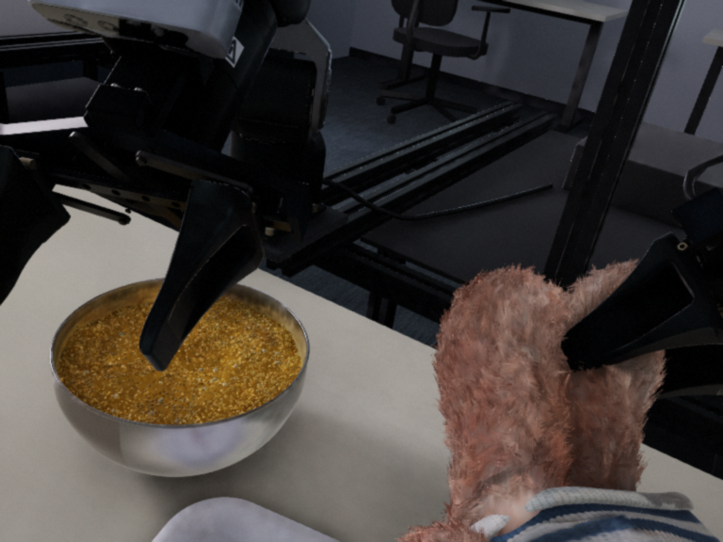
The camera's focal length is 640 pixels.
* **nearest pick (the golden granules at 208,363, the surface at 664,438):** golden granules at 208,363
* **the surface at 691,531 camera depth (inches):** 10
* **more distant of the surface at 632,317 / the surface at 387,428:** surface at 387,428
* **the teddy bear at 557,427 distance to camera (inches):** 11
* **depth at the surface at 457,357 (inches):** 12
* **dist the teddy bear at 557,427 to the golden granules at 208,363 (inches):** 8
* **3D dist the surface at 632,317 to the surface at 691,531 (inches):** 4
